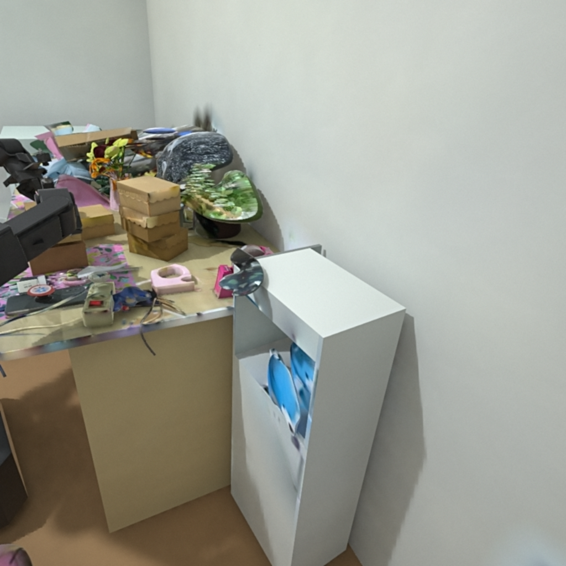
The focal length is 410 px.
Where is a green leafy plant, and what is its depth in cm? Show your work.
Location: (240, 197)
Edges: (185, 185), (262, 204)
Size in pixels = √((262 - 185)² + (204 - 185)²) = 79 px
True size ≈ 24.7 cm
Distance from the camera = focal length × true size / size in pixels = 410 × 24.7 / 79 = 128.2 cm
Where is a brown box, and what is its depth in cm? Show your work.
Location: (170, 221)
Edges: (121, 222), (179, 227)
Size in pixels = √((179 - 121)² + (227 - 222)²) = 58 px
True size ≈ 17.5 cm
Distance from the camera = focal length × true size / size in pixels = 410 × 17.5 / 58 = 123.7 cm
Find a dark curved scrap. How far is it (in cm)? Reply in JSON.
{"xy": [252, 283], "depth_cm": 84.9}
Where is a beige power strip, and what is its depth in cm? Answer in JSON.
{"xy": [93, 315], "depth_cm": 89.4}
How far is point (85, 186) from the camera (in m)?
1.547
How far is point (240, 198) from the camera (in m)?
1.268
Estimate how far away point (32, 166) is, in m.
1.114
